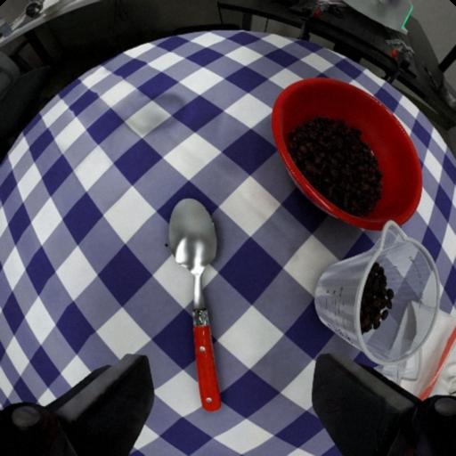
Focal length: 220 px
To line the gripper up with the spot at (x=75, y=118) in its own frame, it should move 211 mm left and 220 mm up.
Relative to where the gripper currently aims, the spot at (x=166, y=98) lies 77 mm left and 229 mm up.
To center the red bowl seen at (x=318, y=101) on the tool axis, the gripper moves 95 mm right and 202 mm up.
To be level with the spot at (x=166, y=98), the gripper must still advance 138 mm.
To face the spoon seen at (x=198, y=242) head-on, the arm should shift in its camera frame up.
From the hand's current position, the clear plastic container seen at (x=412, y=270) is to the right.
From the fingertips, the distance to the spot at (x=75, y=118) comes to 334 mm.
